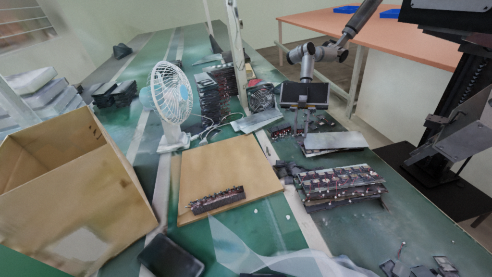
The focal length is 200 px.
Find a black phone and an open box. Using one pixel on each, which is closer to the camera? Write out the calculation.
Black phone: pixel (185, 264), depth ≈ 45.6 cm
Open box: pixel (78, 214), depth ≈ 41.3 cm
Comparison: 41.3 < 45.6
Closer to the camera: open box
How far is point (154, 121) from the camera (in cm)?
103.9
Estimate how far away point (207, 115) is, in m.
0.881
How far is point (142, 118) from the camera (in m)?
1.083
